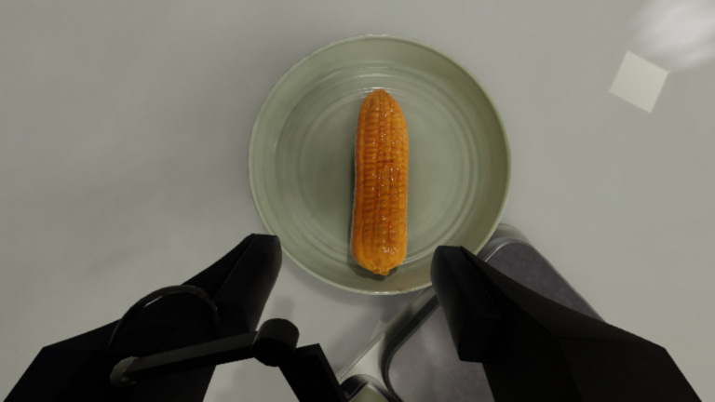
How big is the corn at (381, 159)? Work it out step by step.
True size ≈ 12.9 cm
Edges: (377, 273), (385, 91)
Size in the image = √((385 - 377)² + (273 - 91)²) = 182 px
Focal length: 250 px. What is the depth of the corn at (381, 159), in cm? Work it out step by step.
Depth = focal length · true size / size in the image = 250 · 12.9 / 182 = 17.7 cm
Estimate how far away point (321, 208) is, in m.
0.20
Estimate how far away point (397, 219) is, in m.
0.16
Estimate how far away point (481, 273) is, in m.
0.09
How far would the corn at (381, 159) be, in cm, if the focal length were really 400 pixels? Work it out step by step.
Depth = focal length · true size / size in the image = 400 · 12.9 / 182 = 28.4 cm
